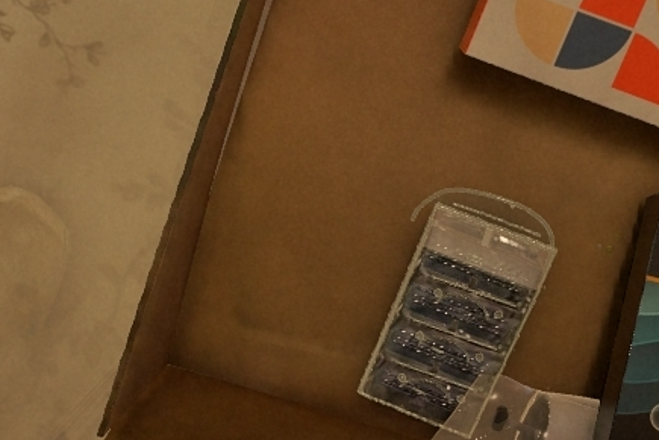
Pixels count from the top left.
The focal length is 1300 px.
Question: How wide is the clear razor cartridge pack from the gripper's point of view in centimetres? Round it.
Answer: 4

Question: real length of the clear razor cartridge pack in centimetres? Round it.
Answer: 9

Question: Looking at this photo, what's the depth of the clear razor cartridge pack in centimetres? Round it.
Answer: 47

